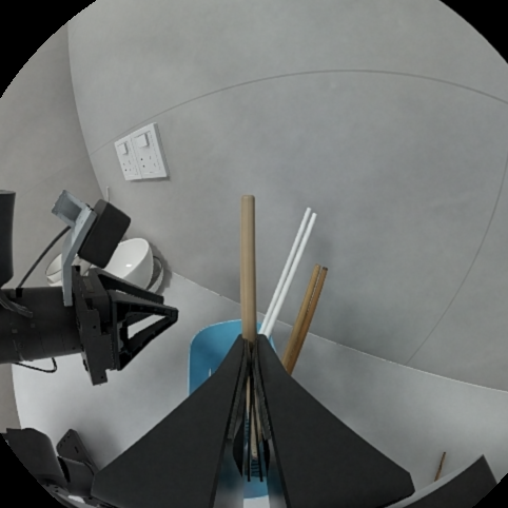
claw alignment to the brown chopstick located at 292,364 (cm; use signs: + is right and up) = 2.8, -5.7
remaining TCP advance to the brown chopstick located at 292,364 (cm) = 3.5
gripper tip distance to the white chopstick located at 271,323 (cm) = 9.7
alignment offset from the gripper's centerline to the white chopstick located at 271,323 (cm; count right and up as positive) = 1.6, -5.3
